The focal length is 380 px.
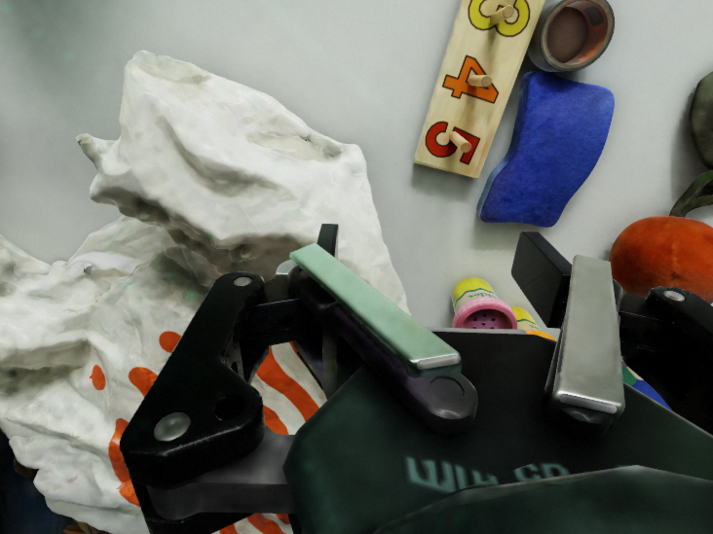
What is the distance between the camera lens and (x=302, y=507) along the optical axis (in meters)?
0.07

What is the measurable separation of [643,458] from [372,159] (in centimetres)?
27.4

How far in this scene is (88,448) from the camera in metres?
0.38

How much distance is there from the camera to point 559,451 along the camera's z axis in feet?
0.23

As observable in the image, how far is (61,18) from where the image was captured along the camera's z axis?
0.28 m

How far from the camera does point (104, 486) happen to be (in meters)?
0.38

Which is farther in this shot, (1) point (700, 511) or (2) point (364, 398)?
(2) point (364, 398)

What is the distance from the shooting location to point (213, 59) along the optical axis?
0.28m

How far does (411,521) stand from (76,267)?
1.395 feet

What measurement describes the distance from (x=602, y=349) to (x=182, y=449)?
83 mm

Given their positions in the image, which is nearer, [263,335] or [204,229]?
[263,335]

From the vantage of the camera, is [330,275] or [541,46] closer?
[330,275]

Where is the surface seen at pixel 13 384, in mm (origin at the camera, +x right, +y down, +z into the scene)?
(-344, 115, 395)

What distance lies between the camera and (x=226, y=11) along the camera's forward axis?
0.875 feet

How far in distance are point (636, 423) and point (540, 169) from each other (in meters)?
0.25

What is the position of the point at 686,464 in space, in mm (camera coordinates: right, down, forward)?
(58, 34, 70)

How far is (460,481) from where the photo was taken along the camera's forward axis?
0.07 metres

